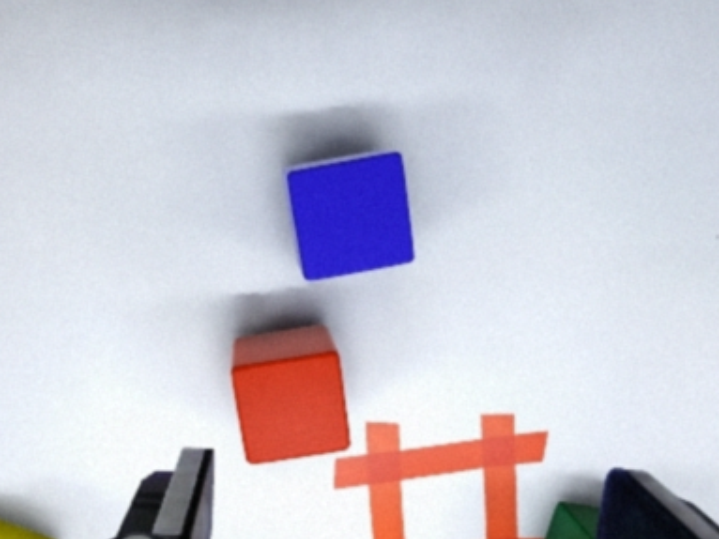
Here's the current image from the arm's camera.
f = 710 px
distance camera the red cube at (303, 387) 12.6 inches
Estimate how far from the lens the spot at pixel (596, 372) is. 15.6 inches
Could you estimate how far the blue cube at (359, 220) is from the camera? 12.3 inches
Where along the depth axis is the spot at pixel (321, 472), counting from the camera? 15.0 inches
